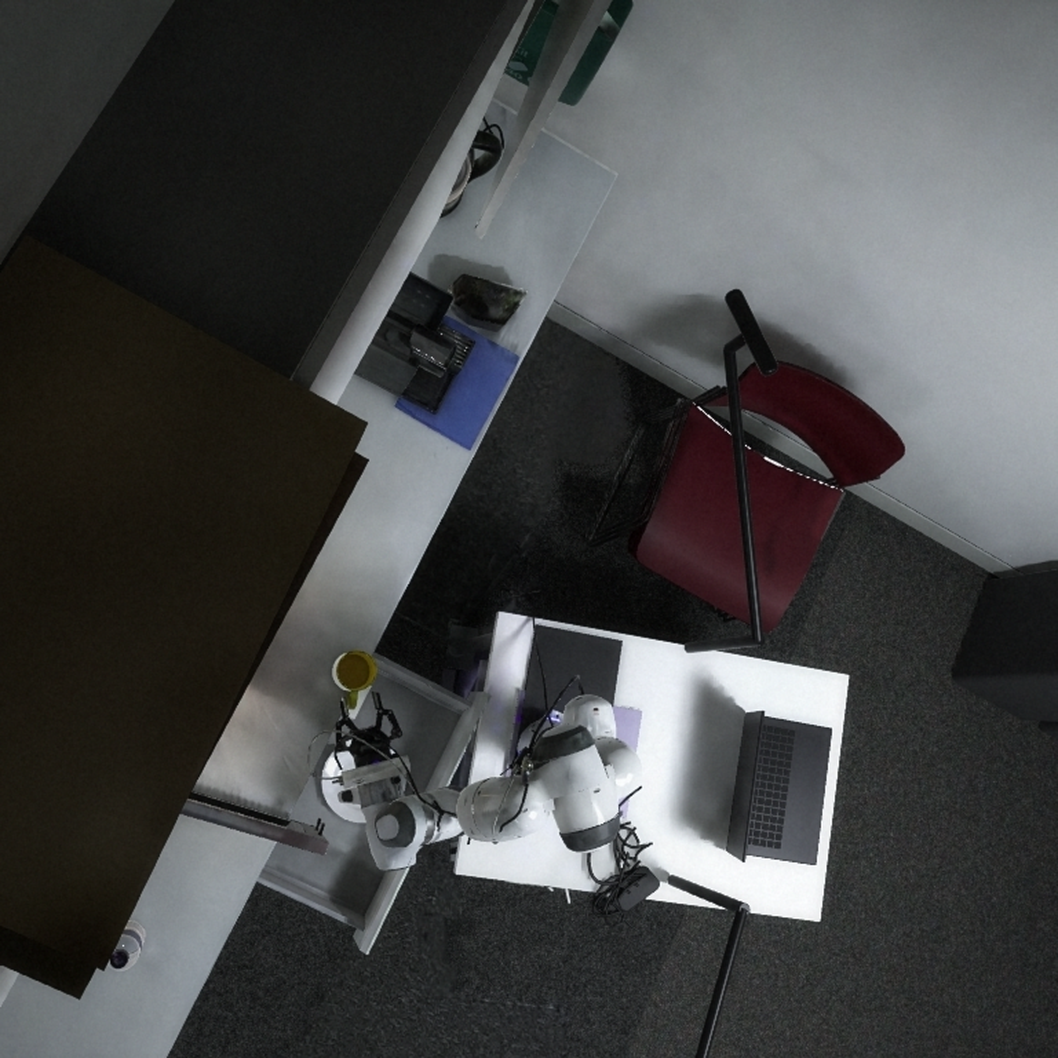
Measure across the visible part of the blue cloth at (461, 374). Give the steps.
Actual size ≈ 24.7 cm
Edge pixels: (431, 429), (483, 337)
Size in pixels = √((483 - 431)² + (429 - 337)²) = 106 px
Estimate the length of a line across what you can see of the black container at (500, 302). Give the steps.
Actual size ≈ 10.7 cm
Edge pixels: (479, 327), (491, 281)
Size in pixels = √((491 - 479)² + (327 - 281)²) = 48 px
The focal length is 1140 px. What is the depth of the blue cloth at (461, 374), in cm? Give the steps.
Depth = focal length × actual size / size in pixels = 1140 × 24.7 / 106 = 265.6 cm
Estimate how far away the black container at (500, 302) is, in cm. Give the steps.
Depth = focal length × actual size / size in pixels = 1140 × 10.7 / 48 = 254.1 cm
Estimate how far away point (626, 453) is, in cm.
359.0
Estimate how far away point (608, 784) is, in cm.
195.6
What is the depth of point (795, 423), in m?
3.064
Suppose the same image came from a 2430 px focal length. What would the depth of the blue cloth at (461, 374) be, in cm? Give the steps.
Depth = focal length × actual size / size in pixels = 2430 × 24.7 / 106 = 566.2 cm
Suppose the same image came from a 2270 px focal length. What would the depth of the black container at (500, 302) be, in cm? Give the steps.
Depth = focal length × actual size / size in pixels = 2270 × 10.7 / 48 = 506.0 cm
